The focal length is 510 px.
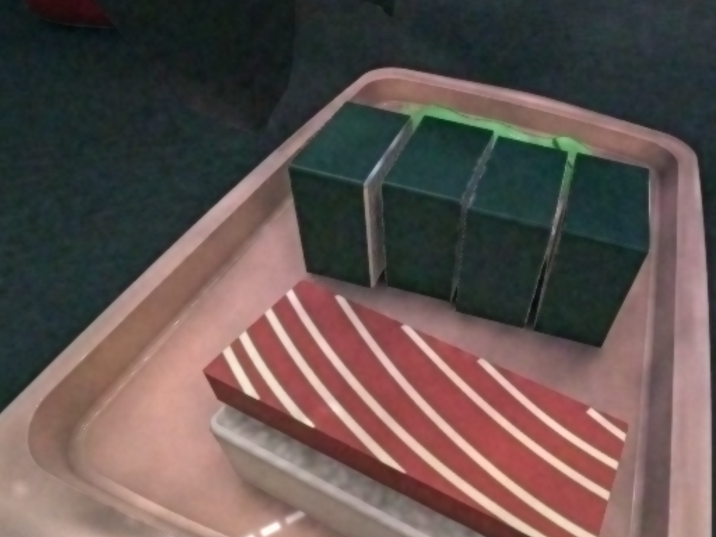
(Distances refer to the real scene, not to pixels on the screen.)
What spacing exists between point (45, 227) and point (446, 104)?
0.15m

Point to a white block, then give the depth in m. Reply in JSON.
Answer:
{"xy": [340, 499], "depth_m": 0.088}

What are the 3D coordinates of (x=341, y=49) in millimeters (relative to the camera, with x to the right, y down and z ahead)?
(-1, -110, 283)

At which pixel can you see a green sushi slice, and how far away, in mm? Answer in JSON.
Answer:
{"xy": [498, 223], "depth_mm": 118}

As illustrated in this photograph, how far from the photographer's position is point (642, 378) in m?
0.12

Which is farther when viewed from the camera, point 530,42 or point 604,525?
point 530,42

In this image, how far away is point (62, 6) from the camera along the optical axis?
28.3cm

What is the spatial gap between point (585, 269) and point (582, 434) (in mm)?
49

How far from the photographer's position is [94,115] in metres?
0.23

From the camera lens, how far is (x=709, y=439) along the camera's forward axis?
0.326 feet

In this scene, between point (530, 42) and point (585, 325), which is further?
point (530, 42)

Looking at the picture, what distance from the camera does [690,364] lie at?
114 mm

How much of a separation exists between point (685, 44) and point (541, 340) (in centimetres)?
28.0

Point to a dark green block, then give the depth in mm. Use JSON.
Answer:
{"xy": [610, 227], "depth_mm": 112}

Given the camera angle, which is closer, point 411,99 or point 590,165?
point 590,165

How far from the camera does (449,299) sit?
0.15m

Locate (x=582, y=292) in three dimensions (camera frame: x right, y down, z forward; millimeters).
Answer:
(59, 6, 121)

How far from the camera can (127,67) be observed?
0.27 metres

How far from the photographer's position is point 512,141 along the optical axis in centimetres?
14.1

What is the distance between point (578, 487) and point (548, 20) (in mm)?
326
